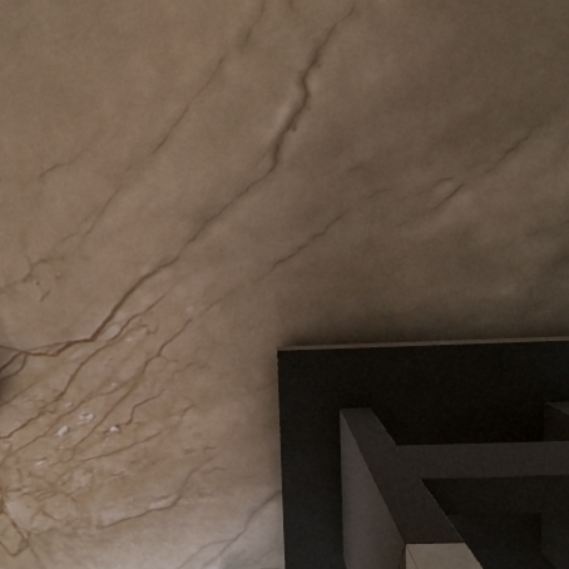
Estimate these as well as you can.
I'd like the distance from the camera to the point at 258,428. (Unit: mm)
258 millimetres from the camera.
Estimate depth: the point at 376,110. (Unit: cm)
The camera is 25 centimetres from the point at 376,110.
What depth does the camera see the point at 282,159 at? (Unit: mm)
Estimated at 254 millimetres.
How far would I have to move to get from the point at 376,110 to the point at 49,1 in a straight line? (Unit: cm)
It's about 16 centimetres.
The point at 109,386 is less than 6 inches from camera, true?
Nope.
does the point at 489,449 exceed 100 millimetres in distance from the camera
Yep.
